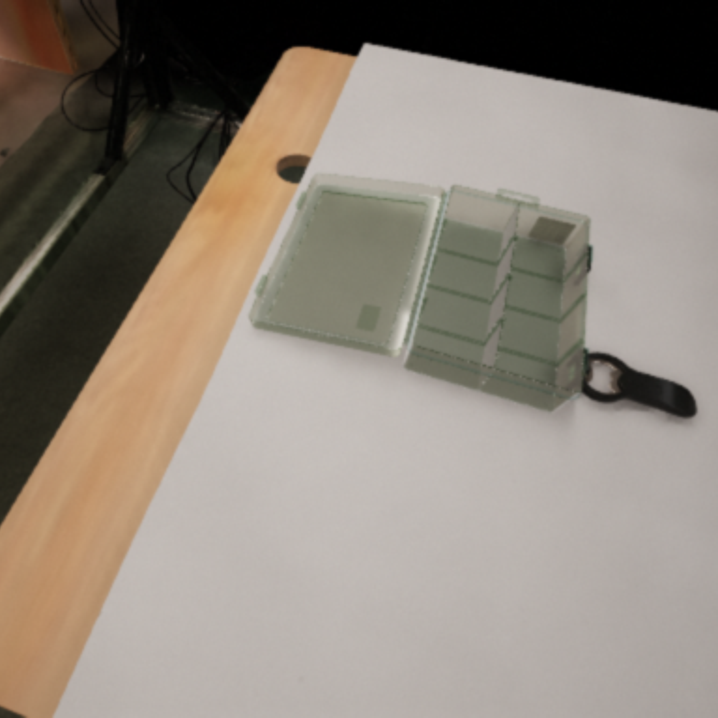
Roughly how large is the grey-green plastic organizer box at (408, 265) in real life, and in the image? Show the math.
Physical size ≈ 27.8 cm
Opposite edges: (288, 231), (587, 317)
Size in the image = √((587 − 288)² + (317 − 231)²) = 311 px
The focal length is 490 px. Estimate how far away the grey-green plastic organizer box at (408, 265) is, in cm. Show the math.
Depth = focal length × physical size / size in the image = 490 × 27.8 / 311 = 43.8 cm
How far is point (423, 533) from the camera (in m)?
0.349
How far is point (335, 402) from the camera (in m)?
0.398
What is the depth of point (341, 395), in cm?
40.2
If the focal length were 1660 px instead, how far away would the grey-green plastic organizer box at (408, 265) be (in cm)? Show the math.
Depth = focal length × physical size / size in the image = 1660 × 27.8 / 311 = 148.4 cm
